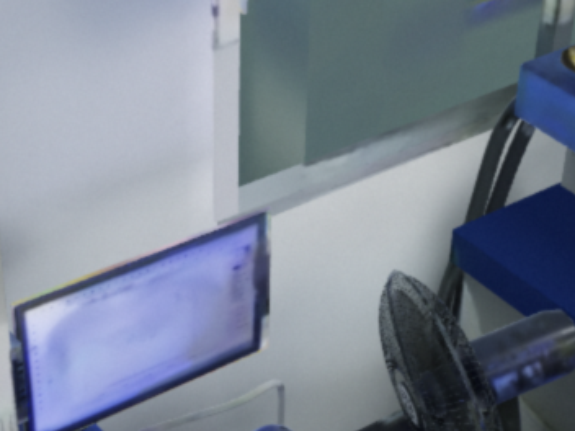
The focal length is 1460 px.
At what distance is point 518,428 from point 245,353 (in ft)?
1.755

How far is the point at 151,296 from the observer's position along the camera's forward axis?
2.174 metres

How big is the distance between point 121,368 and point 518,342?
2.299 ft

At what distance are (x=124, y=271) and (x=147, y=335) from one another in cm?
13.9

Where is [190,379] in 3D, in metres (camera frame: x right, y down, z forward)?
(-0.154, 0.260, 2.318)

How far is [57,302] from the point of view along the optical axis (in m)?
2.072

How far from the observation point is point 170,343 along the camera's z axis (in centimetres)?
225.0

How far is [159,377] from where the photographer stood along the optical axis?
7.457 ft

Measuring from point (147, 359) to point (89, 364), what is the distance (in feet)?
0.346

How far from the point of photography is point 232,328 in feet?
7.601

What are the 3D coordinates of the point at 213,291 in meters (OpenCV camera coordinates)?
(-0.114, 0.117, 2.247)

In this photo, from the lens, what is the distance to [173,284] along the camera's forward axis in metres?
2.190

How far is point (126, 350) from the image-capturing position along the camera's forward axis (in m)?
2.200

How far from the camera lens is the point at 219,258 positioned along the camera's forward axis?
2.220 metres

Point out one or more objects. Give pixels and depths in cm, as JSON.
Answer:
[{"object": "black fan", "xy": [441, 374], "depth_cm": 232.6}, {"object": "monitor", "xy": [136, 356], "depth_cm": 222.0}]
